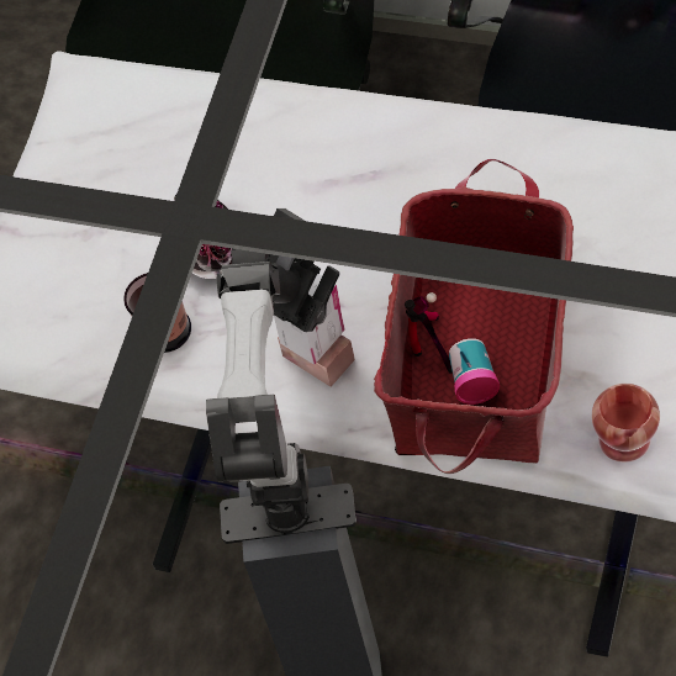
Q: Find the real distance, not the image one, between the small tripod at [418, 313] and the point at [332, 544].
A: Approximately 0.37 meters.
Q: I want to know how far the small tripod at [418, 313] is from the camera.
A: Approximately 3.09 meters.
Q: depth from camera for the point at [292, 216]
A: Approximately 2.93 meters.
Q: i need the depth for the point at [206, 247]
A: Approximately 3.26 meters.
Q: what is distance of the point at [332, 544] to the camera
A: Approximately 3.03 meters.
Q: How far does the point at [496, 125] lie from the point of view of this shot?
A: Approximately 3.39 meters.
